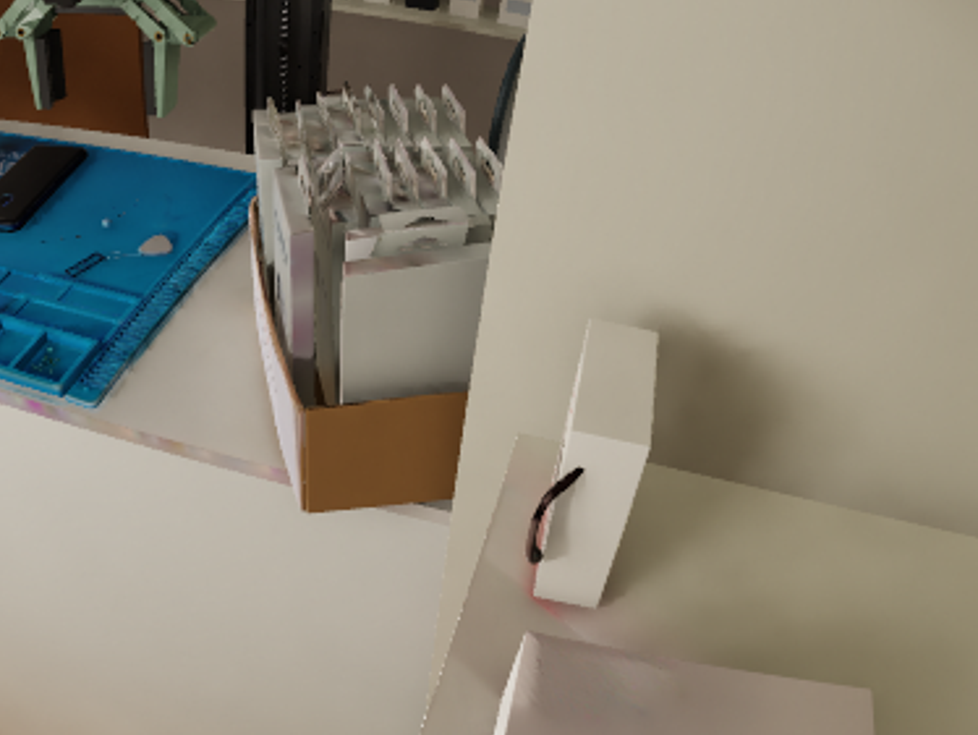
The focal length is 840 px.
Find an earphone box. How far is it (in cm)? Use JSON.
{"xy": [621, 359], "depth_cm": 33.7}
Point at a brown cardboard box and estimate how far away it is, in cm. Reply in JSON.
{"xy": [346, 443], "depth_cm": 47.5}
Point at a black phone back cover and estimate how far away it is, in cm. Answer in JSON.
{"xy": [45, 160], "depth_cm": 76.1}
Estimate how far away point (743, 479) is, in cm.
44.9
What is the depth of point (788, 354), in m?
0.389
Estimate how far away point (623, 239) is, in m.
0.362
